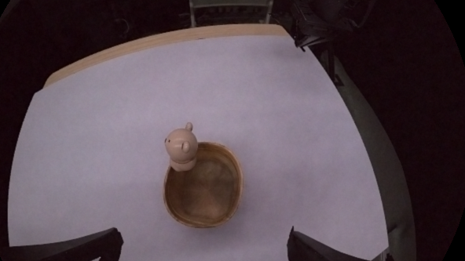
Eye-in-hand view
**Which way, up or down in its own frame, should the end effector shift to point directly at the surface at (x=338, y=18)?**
It's up in the gripper's frame.

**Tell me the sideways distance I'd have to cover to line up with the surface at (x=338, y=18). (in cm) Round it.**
Just about 17 cm to the right.

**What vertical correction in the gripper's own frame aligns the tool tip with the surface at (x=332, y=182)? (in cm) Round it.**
The gripper should go 3 cm down.

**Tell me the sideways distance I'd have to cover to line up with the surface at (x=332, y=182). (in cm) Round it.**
Just about 17 cm to the right.

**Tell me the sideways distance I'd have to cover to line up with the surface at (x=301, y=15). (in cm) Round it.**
Just about 12 cm to the right.

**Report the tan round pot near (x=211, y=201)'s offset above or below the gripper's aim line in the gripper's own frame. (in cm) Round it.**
Go 4 cm down.

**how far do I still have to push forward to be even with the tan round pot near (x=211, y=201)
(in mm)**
Estimated 113 mm.

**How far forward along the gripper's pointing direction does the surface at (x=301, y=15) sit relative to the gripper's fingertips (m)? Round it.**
Roughly 0.14 m ahead of the tips.

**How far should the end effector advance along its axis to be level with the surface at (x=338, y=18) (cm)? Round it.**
Roughly 12 cm ahead of the tips.

